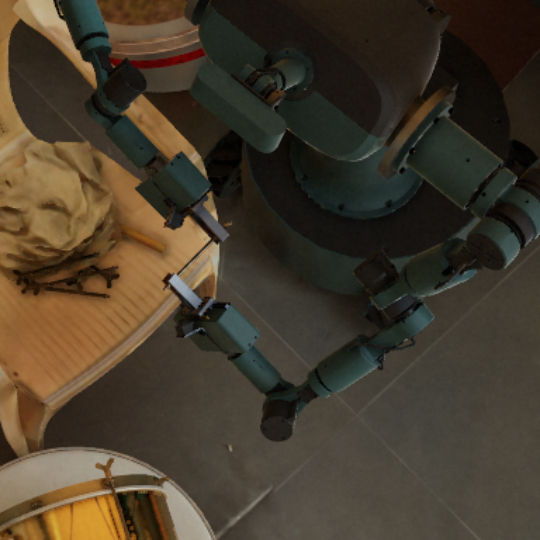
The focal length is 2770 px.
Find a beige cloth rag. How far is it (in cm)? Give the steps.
Pixel: (31, 213)
Edge pixels: (21, 167), (67, 271)
Apparent span = sqrt((67 - 21)^2 + (271 - 167)^2) = 114 px
Physical span: about 20.1 cm
Distance from the camera = focal length * physical span / apparent span = 2770 * 20.1 / 114 = 488.4 cm
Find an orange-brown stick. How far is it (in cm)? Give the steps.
Pixel: (121, 227)
Edge pixels: (118, 226), (164, 250)
Apparent span = sqrt((164 - 118)^2 + (250 - 226)^2) = 52 px
Physical span: about 9.3 cm
Distance from the camera = focal length * physical span / apparent span = 2770 * 9.3 / 52 = 495.4 cm
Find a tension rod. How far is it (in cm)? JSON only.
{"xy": [30, 273], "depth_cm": 480.5}
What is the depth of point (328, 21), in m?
4.067
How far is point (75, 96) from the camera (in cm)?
533.9
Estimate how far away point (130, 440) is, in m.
5.131
